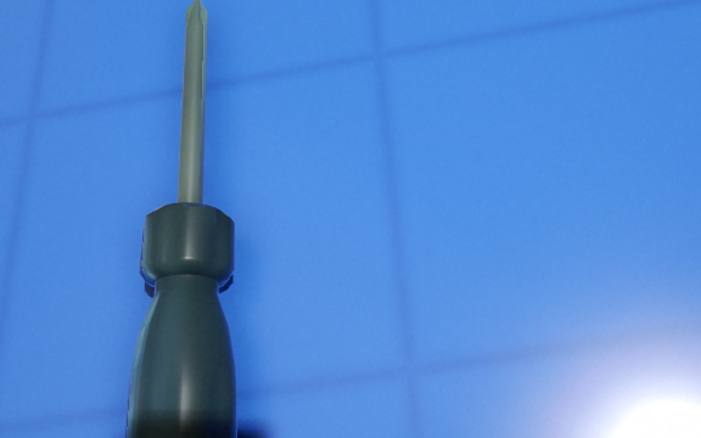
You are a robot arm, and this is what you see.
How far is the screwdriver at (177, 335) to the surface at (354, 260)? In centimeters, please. 4.7 cm
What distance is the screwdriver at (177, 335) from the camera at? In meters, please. 0.132 m
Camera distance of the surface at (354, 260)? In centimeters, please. 15.6 cm
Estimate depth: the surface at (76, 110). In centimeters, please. 18.6 cm
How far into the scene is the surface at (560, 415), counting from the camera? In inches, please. 5.3 in
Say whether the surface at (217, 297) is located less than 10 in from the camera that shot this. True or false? True
